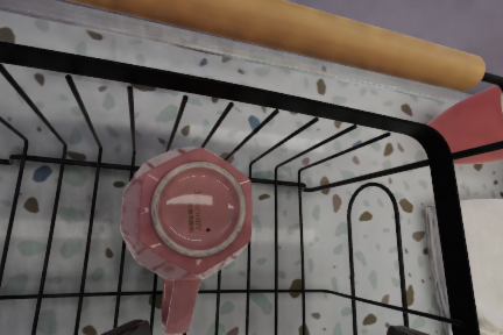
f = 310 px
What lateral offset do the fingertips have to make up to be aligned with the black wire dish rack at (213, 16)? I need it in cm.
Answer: Left: 2cm.
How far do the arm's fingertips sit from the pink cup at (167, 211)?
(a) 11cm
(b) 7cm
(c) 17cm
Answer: b
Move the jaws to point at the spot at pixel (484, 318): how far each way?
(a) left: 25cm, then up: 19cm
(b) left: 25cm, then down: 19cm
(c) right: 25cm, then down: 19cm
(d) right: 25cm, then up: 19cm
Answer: c
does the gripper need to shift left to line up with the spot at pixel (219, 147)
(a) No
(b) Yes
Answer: b
